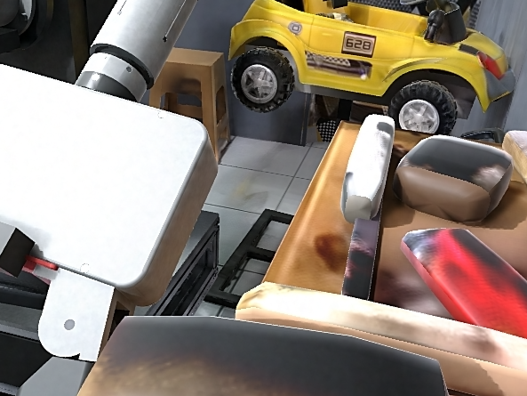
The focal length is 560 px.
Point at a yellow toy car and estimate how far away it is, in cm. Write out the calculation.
Location: (317, 55)
Endpoints: (230, 42), (508, 62)
Size in pixels = √((508 − 230)² + (62 − 42)²) = 279 px
Actual size ≈ 69.5 cm
Distance from the camera = focal length × actual size ÷ size in pixels = 560 × 69.5 ÷ 279 = 139.5 cm
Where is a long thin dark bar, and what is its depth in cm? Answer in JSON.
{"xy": [369, 236], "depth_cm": 33.2}
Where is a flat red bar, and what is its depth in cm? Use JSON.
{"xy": [470, 267], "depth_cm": 29.1}
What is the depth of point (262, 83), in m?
1.437
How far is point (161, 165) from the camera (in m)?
0.337
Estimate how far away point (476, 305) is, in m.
0.264
